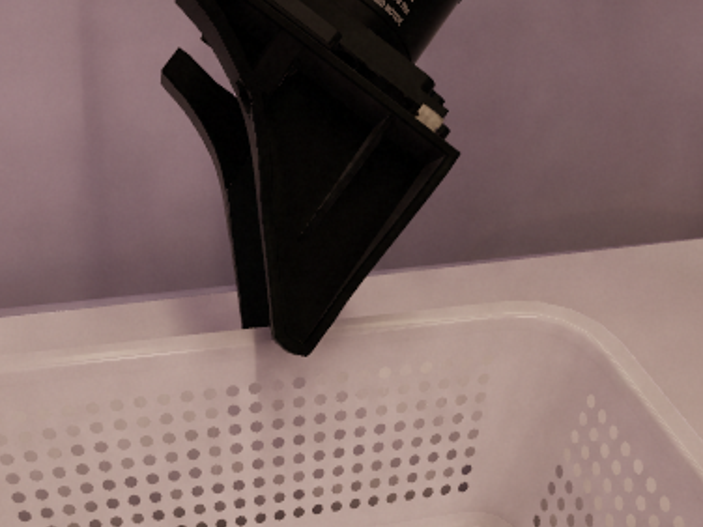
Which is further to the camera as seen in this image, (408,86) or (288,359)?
(288,359)

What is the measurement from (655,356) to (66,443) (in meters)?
0.308

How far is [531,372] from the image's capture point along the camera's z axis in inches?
14.00

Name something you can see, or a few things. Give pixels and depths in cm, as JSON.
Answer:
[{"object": "white plastic basket", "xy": [543, 380], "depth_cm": 35.5}]

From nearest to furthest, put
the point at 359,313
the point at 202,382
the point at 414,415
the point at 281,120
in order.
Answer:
the point at 281,120, the point at 202,382, the point at 414,415, the point at 359,313

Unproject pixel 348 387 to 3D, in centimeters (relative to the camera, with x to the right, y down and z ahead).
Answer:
(-0.1, 4.6, 34.0)

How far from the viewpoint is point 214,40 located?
0.918ft

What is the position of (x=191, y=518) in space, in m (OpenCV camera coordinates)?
(-0.060, 0.096, 0.339)

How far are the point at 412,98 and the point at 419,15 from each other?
3.8 centimetres

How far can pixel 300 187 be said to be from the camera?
0.291 metres

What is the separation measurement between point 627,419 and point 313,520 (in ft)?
0.407

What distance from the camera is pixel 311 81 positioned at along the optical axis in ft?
0.961

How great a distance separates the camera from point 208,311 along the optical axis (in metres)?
0.487

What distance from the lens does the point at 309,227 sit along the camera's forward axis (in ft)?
0.946

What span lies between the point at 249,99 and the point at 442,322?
0.116 m

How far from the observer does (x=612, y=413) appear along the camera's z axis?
0.327 meters

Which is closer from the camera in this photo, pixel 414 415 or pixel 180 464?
pixel 180 464

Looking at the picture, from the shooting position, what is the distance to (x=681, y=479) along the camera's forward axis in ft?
0.964
